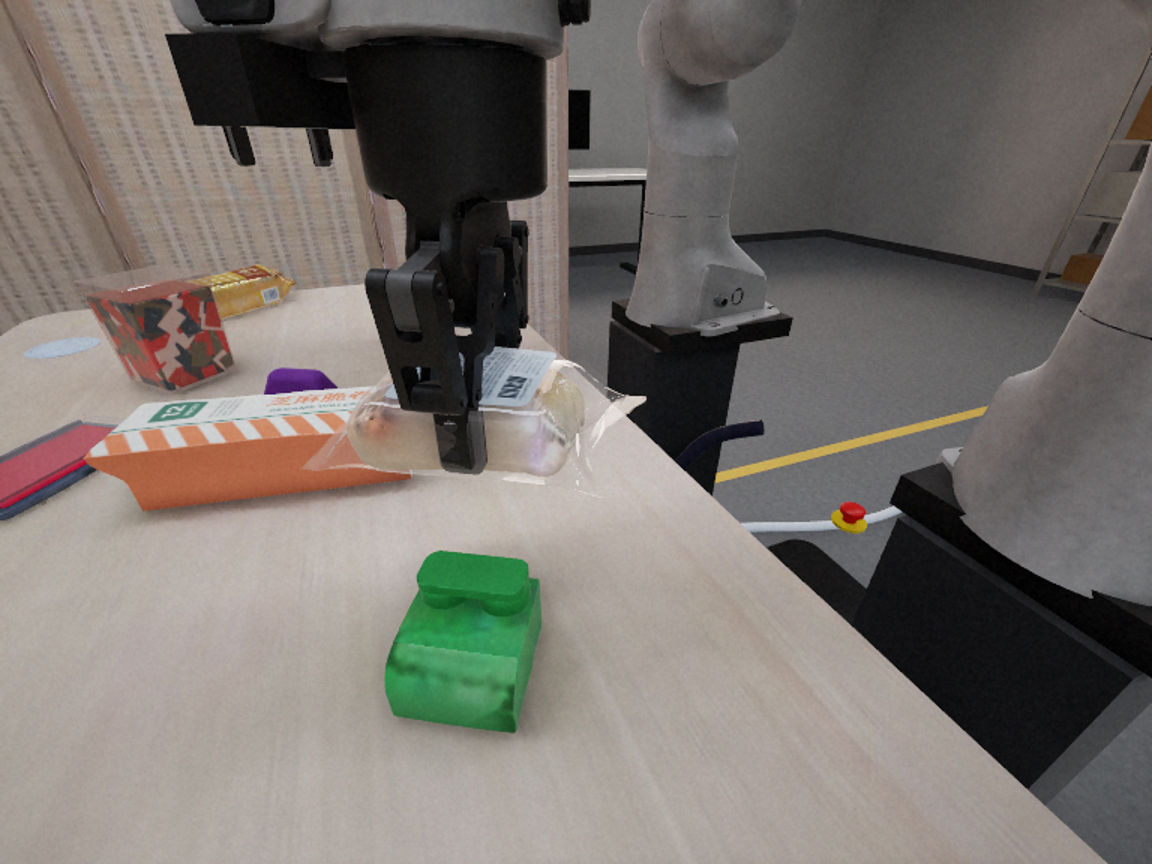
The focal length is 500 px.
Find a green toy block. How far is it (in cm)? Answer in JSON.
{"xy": [447, 630], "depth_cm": 23.9}
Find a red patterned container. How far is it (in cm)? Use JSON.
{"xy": [179, 318], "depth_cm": 52.6}
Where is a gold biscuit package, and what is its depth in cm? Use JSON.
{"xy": [261, 291], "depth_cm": 79.9}
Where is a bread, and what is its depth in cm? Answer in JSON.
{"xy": [555, 407], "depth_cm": 22.9}
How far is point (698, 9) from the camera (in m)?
0.47
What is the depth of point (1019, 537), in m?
0.30
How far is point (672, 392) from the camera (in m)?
0.70
